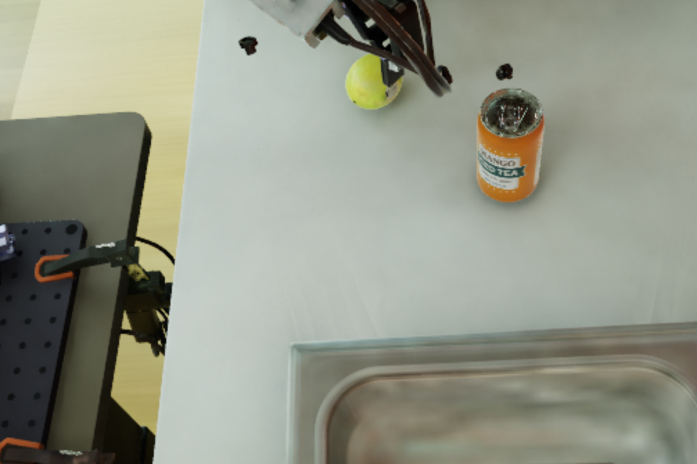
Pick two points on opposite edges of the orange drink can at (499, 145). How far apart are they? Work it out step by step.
Real span ≈ 5.5 cm
Opposite edges: (476, 145), (541, 145)
Apparent span = 541 − 476 = 65 px
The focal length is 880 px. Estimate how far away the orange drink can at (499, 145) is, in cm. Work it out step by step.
Depth = focal length × real span ÷ apparent span = 880 × 5.5 ÷ 65 = 74.5 cm
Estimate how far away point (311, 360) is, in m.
0.765
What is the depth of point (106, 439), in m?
1.044
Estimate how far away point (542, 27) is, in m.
0.934
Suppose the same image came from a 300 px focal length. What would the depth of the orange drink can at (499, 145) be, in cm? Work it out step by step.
Depth = focal length × real span ÷ apparent span = 300 × 5.5 ÷ 65 = 25.4 cm
